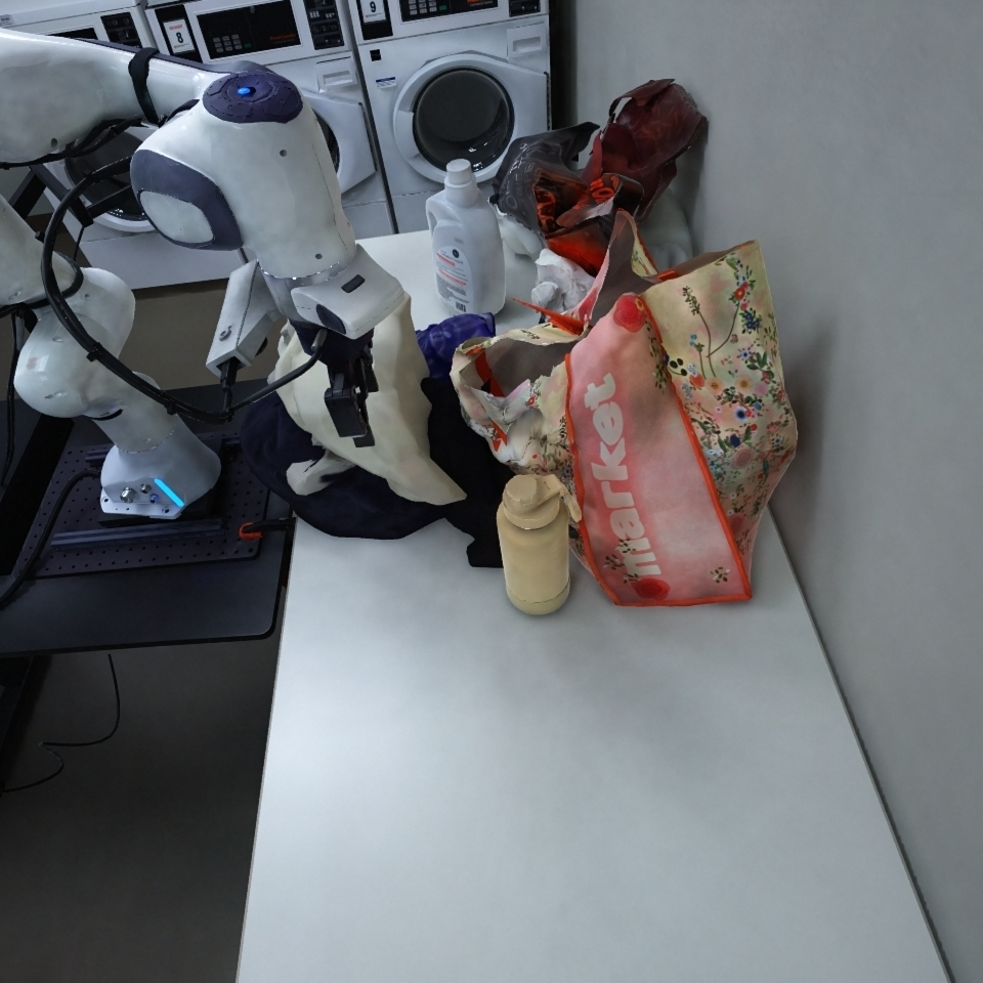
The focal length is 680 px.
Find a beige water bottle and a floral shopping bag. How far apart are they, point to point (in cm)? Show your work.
Beige water bottle: at (524, 568), depth ≈ 88.4 cm
Floral shopping bag: at (644, 402), depth ≈ 84.1 cm
Difference across the image ≈ 25.4 cm
Depth difference = 88.4 - 84.1 = 4.3 cm
Distance = √(difference across the image² + depth difference²) = √(25.4² + 4.3²) = 25.8 cm
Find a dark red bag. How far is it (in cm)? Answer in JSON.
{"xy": [650, 124], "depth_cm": 127.1}
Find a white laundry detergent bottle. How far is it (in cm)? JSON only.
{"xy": [470, 229], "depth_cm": 122.8}
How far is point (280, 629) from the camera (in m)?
2.081
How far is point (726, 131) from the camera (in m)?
1.086
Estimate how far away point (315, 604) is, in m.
1.048
